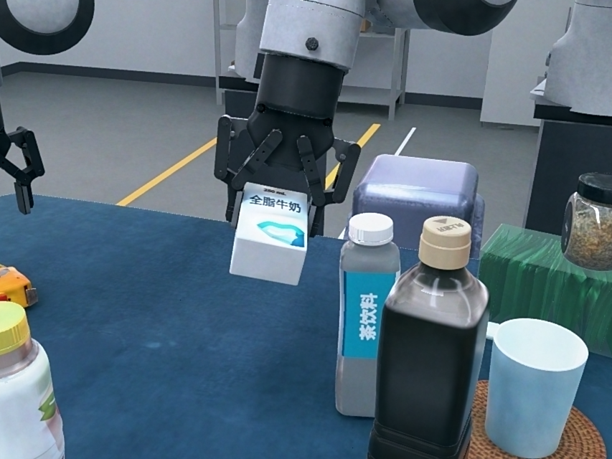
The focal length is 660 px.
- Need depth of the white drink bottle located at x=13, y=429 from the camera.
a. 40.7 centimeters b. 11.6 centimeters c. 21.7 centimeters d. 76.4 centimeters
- a.
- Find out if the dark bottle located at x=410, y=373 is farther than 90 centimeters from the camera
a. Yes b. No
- b.
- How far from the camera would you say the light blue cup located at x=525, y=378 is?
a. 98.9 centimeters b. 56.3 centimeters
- b.
